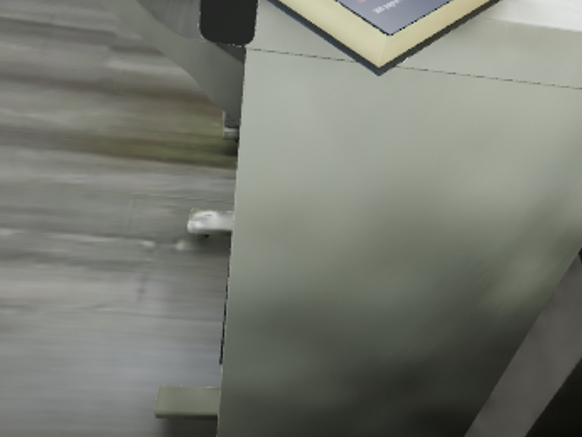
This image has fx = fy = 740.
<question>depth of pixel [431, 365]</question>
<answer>1.061 m</answer>
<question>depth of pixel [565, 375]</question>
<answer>0.918 m</answer>
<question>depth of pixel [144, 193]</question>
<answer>1.726 m</answer>
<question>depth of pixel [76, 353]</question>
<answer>1.481 m</answer>
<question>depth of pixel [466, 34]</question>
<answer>0.609 m</answer>
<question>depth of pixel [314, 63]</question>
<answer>0.643 m</answer>
